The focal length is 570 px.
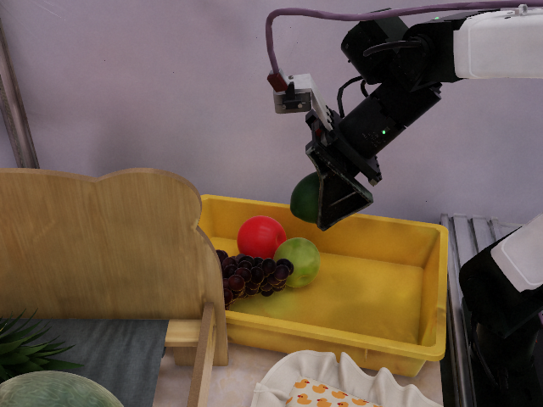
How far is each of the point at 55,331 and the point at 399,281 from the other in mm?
452

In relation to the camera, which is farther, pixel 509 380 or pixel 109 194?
pixel 509 380

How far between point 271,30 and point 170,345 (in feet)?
1.124

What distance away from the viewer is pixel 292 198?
706 millimetres

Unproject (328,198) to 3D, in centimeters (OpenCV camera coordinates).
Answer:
(6.8, -0.6, 67.5)

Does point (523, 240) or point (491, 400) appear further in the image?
point (491, 400)

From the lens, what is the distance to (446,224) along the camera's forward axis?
91.6 cm

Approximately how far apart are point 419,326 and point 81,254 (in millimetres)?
419

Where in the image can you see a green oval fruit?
[309,199]

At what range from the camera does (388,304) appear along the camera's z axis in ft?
2.491

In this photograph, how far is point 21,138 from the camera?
98.5 centimetres

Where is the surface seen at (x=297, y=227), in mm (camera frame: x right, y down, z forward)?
(39, 36, 856)

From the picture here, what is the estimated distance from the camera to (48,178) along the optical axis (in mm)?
542

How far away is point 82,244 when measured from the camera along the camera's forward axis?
0.582m

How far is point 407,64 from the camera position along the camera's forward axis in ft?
1.852

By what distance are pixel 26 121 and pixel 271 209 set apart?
18.42 inches

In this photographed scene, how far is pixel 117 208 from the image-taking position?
55.8cm

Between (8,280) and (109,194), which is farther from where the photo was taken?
(8,280)
